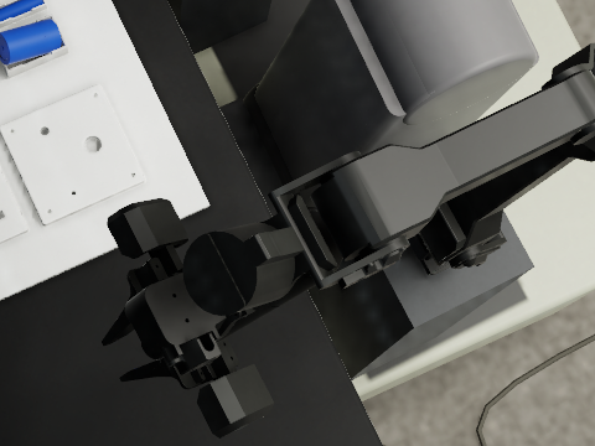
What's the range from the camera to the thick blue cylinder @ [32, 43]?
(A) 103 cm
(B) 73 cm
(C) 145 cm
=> (C) 145 cm
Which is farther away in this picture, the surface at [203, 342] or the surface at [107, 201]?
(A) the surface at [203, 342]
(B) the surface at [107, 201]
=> (B) the surface at [107, 201]
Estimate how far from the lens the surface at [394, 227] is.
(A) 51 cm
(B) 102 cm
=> (B) 102 cm
